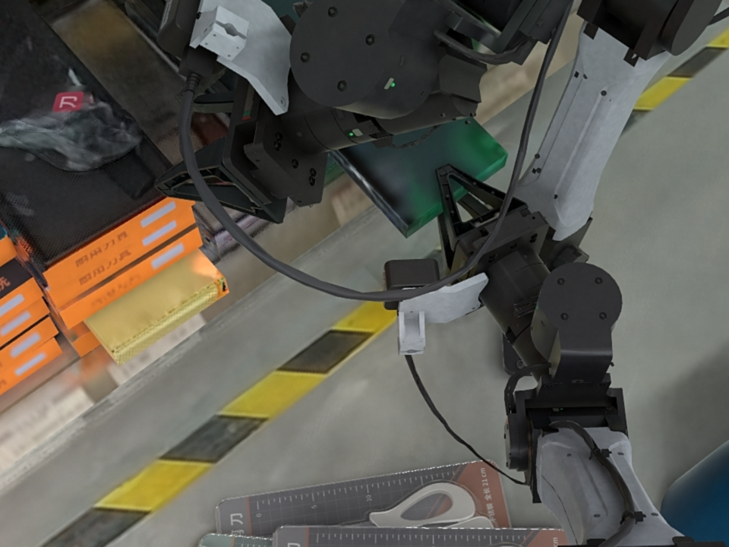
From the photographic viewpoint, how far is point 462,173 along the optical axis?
0.901m

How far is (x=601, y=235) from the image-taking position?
3.738 feet

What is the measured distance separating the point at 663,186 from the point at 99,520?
65.8 cm

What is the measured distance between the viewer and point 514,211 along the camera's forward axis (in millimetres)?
863

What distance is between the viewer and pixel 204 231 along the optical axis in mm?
971

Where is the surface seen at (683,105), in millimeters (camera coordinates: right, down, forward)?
(354, -187, 1221)

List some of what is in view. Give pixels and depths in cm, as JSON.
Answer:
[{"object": "boxed knife", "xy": [136, 274], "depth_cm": 90.4}]

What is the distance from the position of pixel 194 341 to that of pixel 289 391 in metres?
0.109

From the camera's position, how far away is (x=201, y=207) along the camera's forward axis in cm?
97.1

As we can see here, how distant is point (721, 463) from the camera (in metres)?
0.887

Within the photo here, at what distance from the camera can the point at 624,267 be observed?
1119 mm

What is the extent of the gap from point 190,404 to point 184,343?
0.214 feet

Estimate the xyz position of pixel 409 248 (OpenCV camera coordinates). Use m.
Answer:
(0.046, -0.025, 1.137)

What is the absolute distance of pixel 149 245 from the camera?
894 mm

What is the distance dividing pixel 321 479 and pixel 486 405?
17.1 centimetres

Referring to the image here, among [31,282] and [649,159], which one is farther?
[649,159]

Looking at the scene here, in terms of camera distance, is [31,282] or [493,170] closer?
[31,282]

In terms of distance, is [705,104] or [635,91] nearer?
[635,91]
